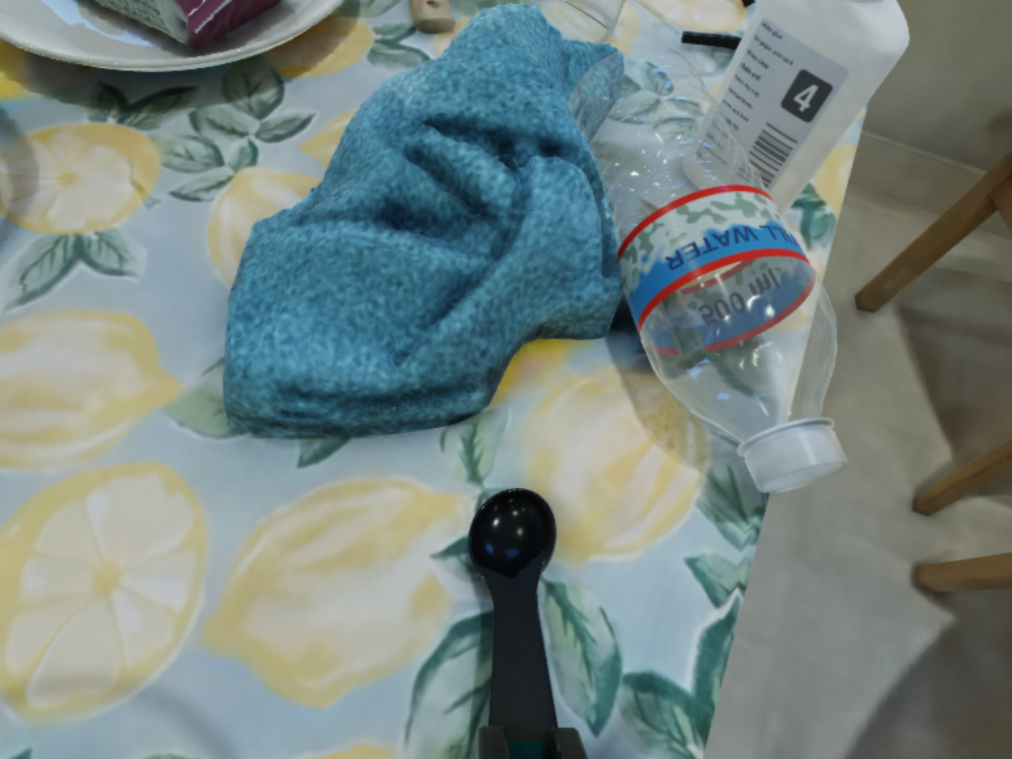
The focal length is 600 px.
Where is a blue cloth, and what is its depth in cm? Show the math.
Position in the image: (420, 177)
Edges: (416, 66), (424, 430)
Apparent size = √((424 - 416)² + (430 - 66)²) = 364 px
True size ≈ 15.0 cm
Depth = focal length × true size / apparent size = 600 × 15.0 / 364 = 24.7 cm
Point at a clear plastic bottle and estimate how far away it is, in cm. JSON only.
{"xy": [703, 327], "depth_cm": 20.5}
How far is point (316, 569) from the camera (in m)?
0.206
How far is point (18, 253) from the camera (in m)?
0.267
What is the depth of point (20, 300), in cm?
25.4
